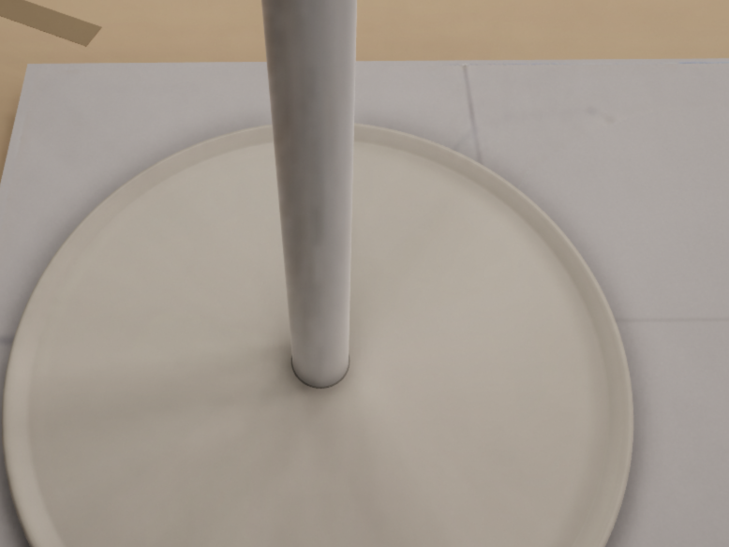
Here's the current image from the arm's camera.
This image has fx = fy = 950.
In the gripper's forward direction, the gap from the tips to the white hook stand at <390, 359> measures 22.2 cm.
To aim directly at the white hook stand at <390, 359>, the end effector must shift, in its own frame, down.
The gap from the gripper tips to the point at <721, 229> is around 33.6 cm.
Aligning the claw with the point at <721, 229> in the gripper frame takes 15.8 cm right and 9.7 cm down.
